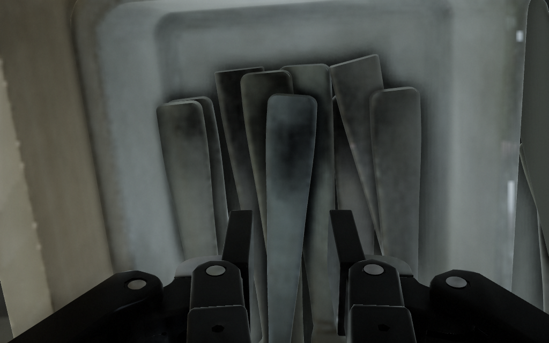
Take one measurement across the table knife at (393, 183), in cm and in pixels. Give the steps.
True size ≈ 1.6 cm
Endpoints: (375, 184), (419, 183)
Size in the image = √((419 − 375)² + (184 − 183)²) = 44 px
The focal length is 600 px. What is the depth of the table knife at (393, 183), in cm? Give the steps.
Distance from the camera = focal length × true size / size in the image = 600 × 1.6 / 44 = 21.8 cm
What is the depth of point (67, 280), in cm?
16.0
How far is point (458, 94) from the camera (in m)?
0.20
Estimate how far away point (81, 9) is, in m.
0.17
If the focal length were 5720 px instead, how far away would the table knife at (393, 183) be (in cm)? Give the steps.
Distance from the camera = focal length × true size / size in the image = 5720 × 1.6 / 44 = 208.0 cm
